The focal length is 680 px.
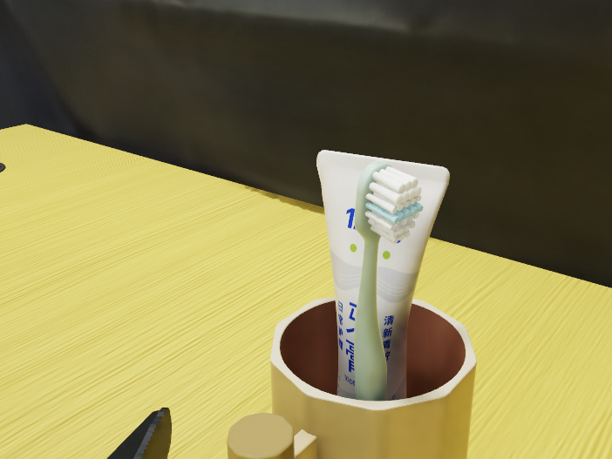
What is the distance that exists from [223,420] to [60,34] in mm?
640

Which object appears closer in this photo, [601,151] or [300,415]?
[300,415]

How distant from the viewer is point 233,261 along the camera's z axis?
1.899 ft

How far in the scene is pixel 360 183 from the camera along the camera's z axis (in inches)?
7.71

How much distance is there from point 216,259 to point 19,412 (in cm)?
21.6

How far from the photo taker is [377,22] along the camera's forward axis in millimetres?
540

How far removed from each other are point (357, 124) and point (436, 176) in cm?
33.3

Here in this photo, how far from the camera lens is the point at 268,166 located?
0.712 metres

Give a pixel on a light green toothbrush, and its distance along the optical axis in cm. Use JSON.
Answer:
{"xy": [385, 194], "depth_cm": 19.1}

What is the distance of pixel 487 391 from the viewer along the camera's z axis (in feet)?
1.350

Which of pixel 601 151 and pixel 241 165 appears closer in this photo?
pixel 601 151

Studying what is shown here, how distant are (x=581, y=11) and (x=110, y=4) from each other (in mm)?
542

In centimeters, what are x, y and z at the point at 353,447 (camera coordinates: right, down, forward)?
(1.7, 7.7, 24.3)

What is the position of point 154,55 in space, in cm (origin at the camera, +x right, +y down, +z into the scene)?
(-16.3, -18.8, 73.2)

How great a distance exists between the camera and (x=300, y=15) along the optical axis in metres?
0.594

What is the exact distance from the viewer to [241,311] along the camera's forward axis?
0.504 metres

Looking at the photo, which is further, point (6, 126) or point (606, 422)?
point (6, 126)

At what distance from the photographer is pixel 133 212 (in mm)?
681
